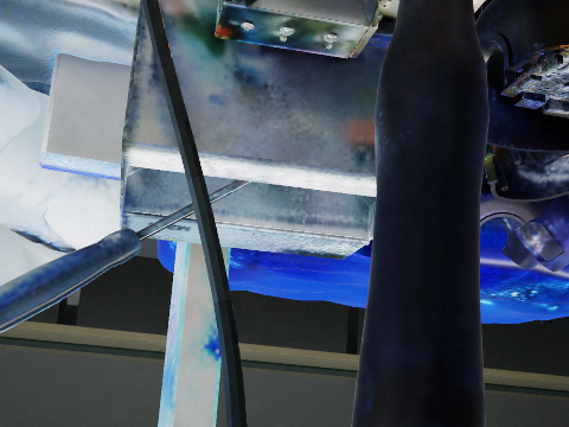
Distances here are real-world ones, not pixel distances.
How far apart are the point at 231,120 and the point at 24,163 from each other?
236 mm

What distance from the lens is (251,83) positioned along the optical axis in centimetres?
28.2

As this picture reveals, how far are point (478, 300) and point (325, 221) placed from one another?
167 millimetres

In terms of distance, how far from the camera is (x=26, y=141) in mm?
466

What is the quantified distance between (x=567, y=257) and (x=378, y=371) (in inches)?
17.57

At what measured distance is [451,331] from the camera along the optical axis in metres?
0.207

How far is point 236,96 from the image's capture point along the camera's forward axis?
0.917ft

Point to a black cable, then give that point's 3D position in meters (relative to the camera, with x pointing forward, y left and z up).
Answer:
(171, 77), at (0.221, 0.033, 0.040)

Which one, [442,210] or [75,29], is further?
[75,29]

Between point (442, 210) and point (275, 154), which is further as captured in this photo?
point (275, 154)

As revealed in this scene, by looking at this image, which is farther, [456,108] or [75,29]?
[75,29]

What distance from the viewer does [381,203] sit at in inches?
8.93

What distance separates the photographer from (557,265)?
0.611 m

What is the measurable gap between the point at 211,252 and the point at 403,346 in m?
0.058

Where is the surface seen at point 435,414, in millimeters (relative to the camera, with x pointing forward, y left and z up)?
(200, -40, -53)

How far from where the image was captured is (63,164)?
456 millimetres

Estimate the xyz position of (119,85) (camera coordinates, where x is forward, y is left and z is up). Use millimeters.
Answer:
(466, 102, 78)

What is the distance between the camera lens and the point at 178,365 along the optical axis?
1.381ft
